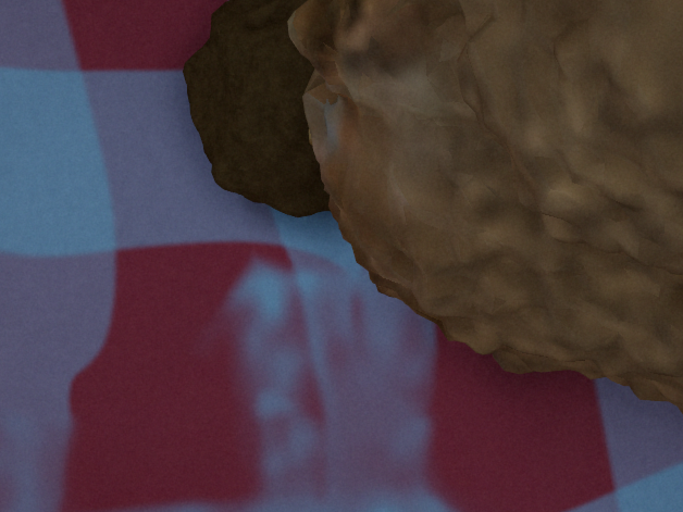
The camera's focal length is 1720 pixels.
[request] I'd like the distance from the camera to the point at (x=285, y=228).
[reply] 0.391 meters
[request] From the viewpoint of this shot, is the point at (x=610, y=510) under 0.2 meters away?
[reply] no
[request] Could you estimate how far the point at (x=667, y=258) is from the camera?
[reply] 0.255 meters
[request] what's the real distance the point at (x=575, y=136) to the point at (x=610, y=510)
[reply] 0.165 meters
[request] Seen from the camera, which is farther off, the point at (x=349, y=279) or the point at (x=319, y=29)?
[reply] the point at (x=349, y=279)
